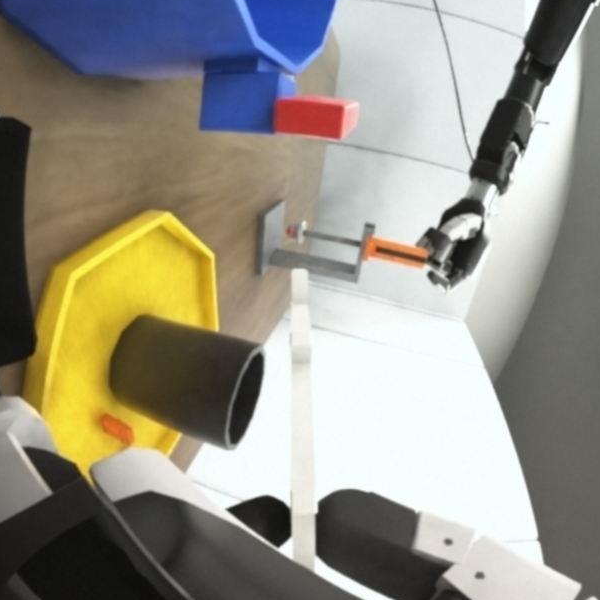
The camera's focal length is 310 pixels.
The camera depth at the small orange block at column 111, row 422 is 14 cm.
The camera depth at the small blade at column 308, row 486 is 4 cm.
The camera depth at the grey metal stand at column 268, row 220 is 36 cm.
The camera depth at pixel column 206, row 458 is 33 cm.
